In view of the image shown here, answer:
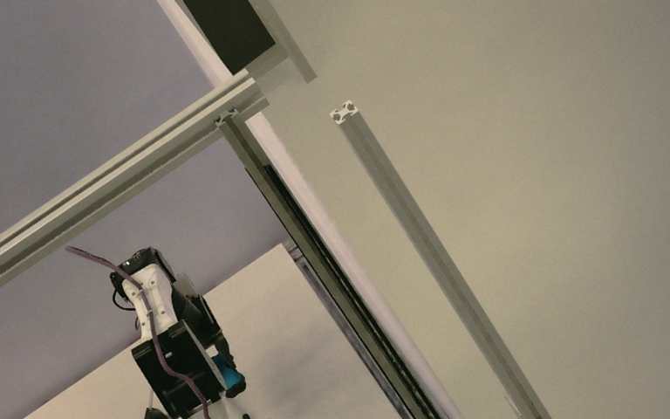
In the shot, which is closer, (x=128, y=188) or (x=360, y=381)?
(x=128, y=188)

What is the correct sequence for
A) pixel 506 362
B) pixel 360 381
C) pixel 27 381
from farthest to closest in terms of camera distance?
1. pixel 27 381
2. pixel 360 381
3. pixel 506 362

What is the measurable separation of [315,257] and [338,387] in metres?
0.977

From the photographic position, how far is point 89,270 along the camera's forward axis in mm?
4365

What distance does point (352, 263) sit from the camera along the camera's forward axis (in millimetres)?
3609

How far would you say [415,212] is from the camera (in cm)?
313.6

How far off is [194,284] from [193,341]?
741 millimetres

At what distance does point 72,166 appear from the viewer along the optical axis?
167.29 inches

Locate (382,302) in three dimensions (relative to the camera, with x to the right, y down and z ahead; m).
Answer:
(0.065, 0.128, 3.489)

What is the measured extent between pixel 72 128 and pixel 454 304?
3.849ft

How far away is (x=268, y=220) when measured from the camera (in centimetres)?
444.8

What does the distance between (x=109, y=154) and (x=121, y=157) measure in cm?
120.3

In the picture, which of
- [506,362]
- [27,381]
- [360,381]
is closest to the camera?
[506,362]

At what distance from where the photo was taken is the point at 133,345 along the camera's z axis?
4.456 meters

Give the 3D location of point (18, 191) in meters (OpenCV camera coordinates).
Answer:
(-0.528, -0.030, 4.236)

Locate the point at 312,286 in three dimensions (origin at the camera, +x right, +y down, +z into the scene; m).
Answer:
(-0.038, 0.133, 4.367)

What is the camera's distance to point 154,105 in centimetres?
424.7

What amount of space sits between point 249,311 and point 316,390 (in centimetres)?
27.8

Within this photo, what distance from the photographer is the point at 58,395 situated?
445.5 cm

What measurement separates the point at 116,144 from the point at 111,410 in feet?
1.529

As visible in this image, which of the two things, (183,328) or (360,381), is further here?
(360,381)

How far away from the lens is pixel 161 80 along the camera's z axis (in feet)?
13.871

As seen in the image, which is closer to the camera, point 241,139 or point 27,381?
point 241,139
